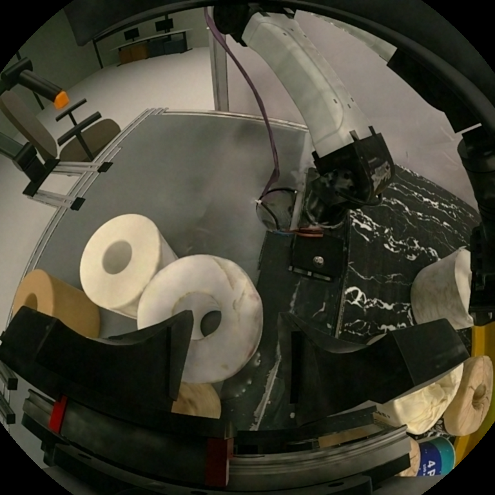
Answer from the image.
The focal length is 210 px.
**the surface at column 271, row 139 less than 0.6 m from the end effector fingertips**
yes

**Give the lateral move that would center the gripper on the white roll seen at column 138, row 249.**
0.098 m left

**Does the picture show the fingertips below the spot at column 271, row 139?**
yes

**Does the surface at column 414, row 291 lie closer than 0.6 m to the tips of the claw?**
yes

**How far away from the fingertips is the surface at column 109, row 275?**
0.131 m

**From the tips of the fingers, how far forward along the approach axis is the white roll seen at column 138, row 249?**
0.061 m

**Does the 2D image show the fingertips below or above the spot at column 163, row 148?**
below

